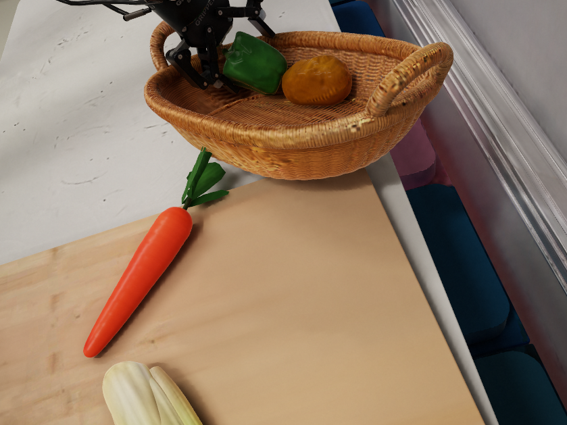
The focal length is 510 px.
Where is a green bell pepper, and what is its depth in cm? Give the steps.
Location: (255, 63)
Edge pixels: (222, 49), (281, 78)
Apparent size = sqrt((281 - 222)^2 + (78 - 49)^2) = 66 px
Physical size: about 9.2 cm
Depth = focal length * physical size / apparent size = 510 * 9.2 / 66 = 71.1 cm
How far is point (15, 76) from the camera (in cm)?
88.8
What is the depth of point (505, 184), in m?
0.68
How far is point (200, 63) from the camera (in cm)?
69.8
